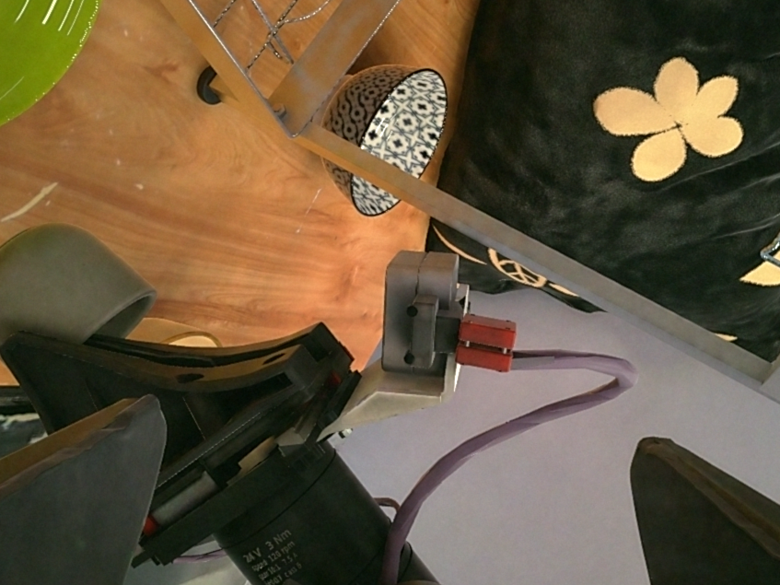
(1) I need to know whether the grey mug is less than 30 centimeters from the hand's fingertips.
Solution: yep
(2) How much space is there between your fingertips and the spot at pixel [116, 9]? Give it in centimetres.
Solution: about 32.7 centimeters
(3) What's the lateral misalignment of the spot at pixel [147, 383] relative to the jaws? Give it in centimetres.
Solution: left by 9.4 centimeters
(4) I want to know how far the spot at pixel [147, 383] is from the camera. Give it in centimetres.
Solution: about 29.2 centimeters
